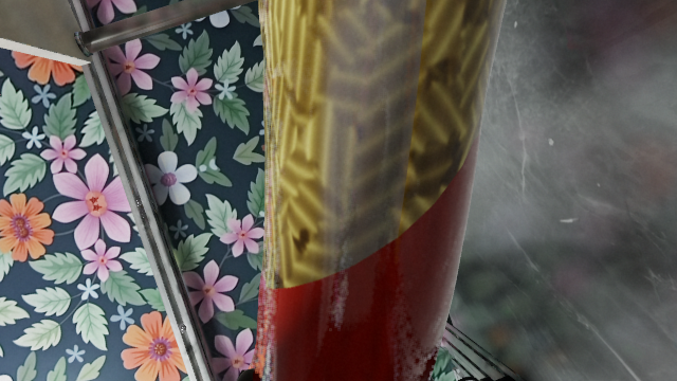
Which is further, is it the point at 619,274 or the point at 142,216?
the point at 142,216

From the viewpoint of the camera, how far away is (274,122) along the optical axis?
6.4 centimetres

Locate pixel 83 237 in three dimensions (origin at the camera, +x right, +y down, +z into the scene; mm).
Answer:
(-405, 75, 655)

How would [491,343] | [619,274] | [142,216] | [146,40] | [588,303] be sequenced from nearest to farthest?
[619,274] < [588,303] < [491,343] < [142,216] < [146,40]

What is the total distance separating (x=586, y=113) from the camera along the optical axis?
0.224m

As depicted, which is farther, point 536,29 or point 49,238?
point 49,238

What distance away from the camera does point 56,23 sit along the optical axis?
1.468ft

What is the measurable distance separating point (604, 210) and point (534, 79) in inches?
3.35

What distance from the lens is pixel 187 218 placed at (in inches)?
26.54

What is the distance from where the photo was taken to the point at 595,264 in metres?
0.257

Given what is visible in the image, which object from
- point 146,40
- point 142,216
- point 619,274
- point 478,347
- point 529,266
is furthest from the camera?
point 146,40

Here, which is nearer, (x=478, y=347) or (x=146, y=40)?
(x=478, y=347)

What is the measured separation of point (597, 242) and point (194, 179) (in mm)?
580

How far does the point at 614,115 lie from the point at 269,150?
203mm

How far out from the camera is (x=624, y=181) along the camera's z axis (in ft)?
0.702

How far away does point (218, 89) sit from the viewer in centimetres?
68.9

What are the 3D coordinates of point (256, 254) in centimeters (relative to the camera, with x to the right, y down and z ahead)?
(-13.5, 10.5, 68.4)

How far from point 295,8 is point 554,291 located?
1.052ft

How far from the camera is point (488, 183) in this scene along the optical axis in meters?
0.359

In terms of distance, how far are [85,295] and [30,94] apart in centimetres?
32.7

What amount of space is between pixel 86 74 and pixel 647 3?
2.248ft

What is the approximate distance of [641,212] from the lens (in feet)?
0.689

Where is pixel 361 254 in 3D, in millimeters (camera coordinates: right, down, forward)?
(3, 8, 52)
